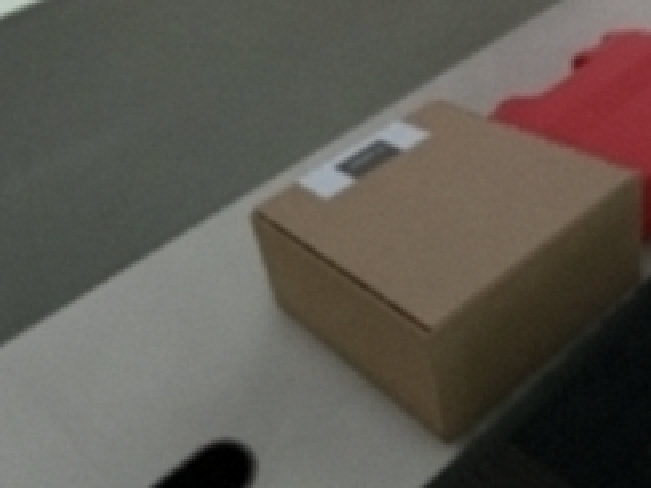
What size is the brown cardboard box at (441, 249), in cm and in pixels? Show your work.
True span ≈ 26.1 cm
Edges: (328, 346), (564, 144)
Span in the image = √((564 − 328)² + (346 − 144)²) = 311 px
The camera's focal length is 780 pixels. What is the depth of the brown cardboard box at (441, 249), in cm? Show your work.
Depth = focal length × true span / span in the image = 780 × 26.1 / 311 = 65.5 cm
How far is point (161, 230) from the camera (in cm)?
33.8
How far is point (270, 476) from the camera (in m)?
0.580
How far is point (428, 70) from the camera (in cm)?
40.8
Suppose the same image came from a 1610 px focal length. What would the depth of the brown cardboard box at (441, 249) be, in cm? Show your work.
Depth = focal length × true span / span in the image = 1610 × 26.1 / 311 = 135.1 cm
